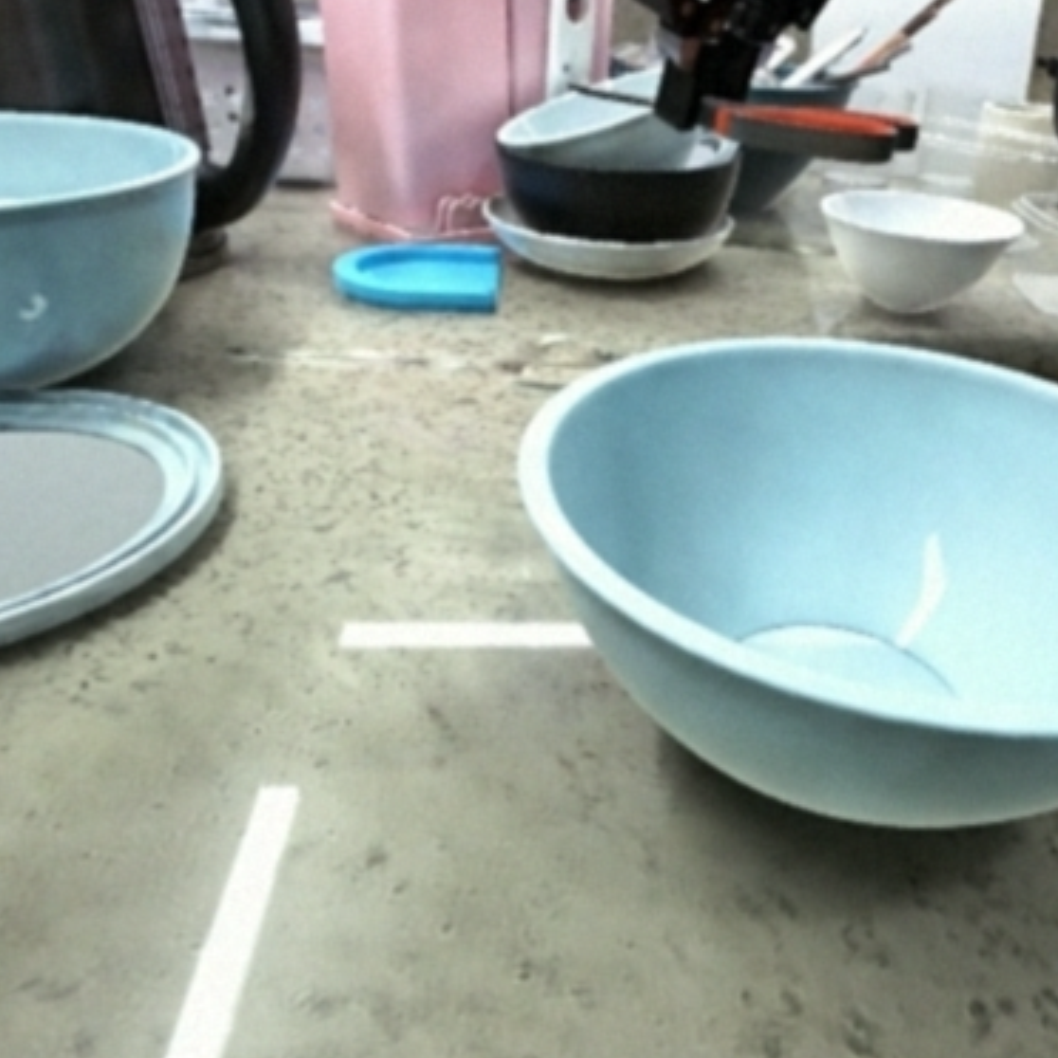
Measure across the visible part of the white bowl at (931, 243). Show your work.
True size: about 10.2 cm
Edges: (836, 251), (1006, 251)
Apparent size = 1006 - 836 = 170 px
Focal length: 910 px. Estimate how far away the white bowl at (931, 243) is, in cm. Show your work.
Depth = focal length * true size / apparent size = 910 * 10.2 / 170 = 54.6 cm
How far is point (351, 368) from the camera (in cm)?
46.5
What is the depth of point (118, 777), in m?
0.231
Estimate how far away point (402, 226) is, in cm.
65.1
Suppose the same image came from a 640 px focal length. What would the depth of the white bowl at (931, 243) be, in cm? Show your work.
Depth = focal length * true size / apparent size = 640 * 10.2 / 170 = 38.4 cm
